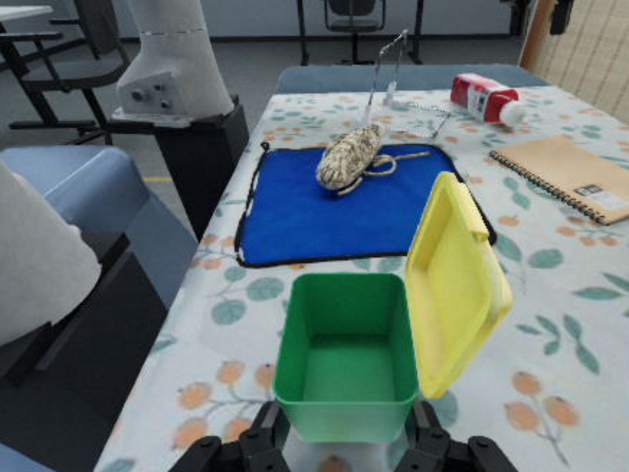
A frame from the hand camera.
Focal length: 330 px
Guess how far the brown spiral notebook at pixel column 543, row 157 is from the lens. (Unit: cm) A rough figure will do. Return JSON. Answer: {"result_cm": 48}
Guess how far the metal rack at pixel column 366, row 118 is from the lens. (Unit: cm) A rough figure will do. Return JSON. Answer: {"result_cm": 61}
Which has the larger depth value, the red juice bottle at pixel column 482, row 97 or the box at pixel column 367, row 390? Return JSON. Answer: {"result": "red juice bottle"}
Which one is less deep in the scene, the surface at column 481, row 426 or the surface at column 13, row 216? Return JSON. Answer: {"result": "surface at column 481, row 426"}
